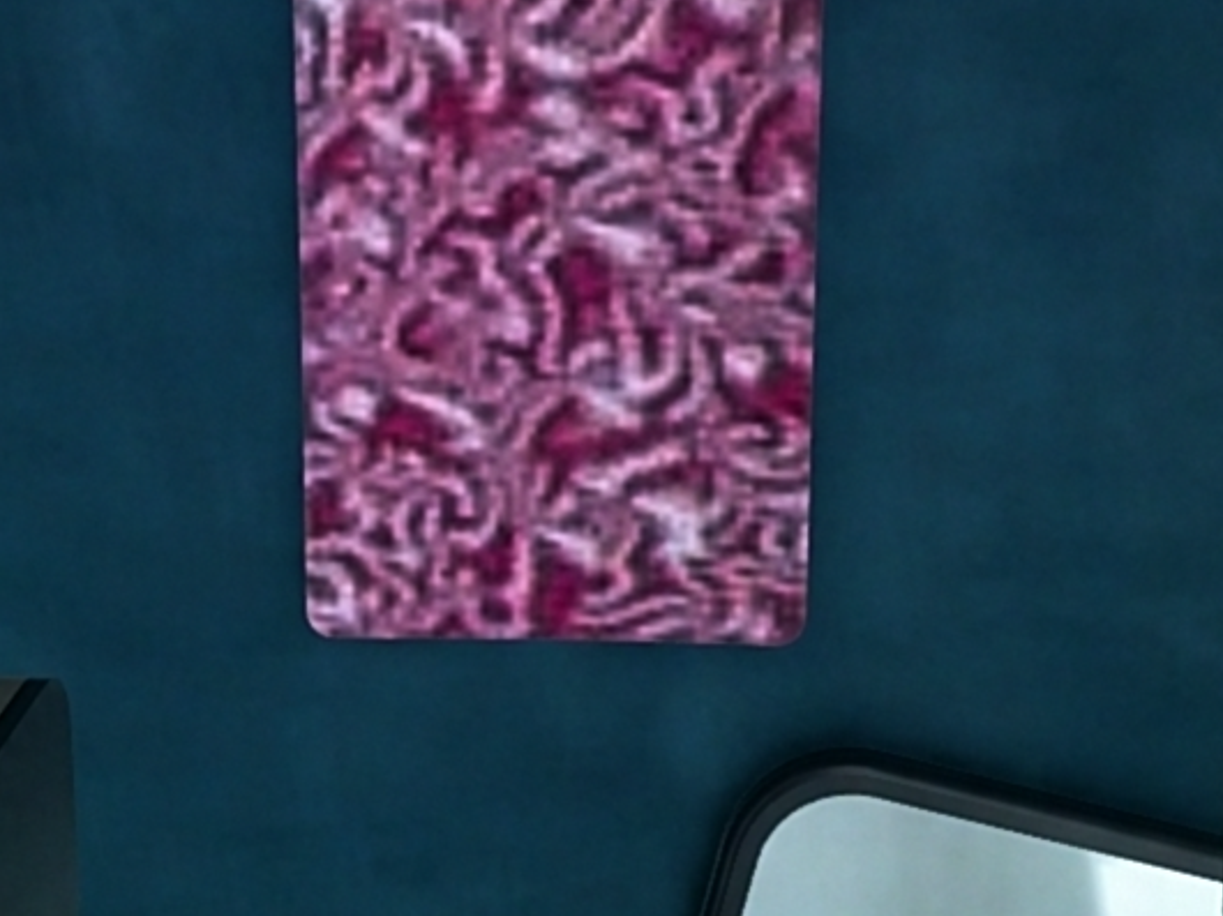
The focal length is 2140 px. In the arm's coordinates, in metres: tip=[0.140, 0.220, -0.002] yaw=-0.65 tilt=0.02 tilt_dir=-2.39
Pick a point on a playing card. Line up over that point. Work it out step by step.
Playing card: pixel (568, 234)
Where the gripper would land: (651, 405)
Gap right in the image ≈ -0.010 m
Gap up in the image ≈ 0.019 m
Image right, in the arm's axes = (cos(yaw), sin(yaw)) = (cos(-0.65), sin(-0.65)) = (0.796, -0.605)
Image up, in the arm's axes = (-sin(yaw), cos(yaw)) = (0.605, 0.796)
Move = gap right · image right + gap up · image up = -0.010 · (0.796, -0.605) + 0.019 · (0.605, 0.796) = (0.004, 0.021) m
New position = tip + move = (0.140, 0.220) + (0.004, 0.021) = (0.144, 0.241) m
Distance to move = √(0.004² + 0.021²) = 0.021 m
Lined up to begin with (within 0.02 m)? 0.021 ≥ 0.02, so no
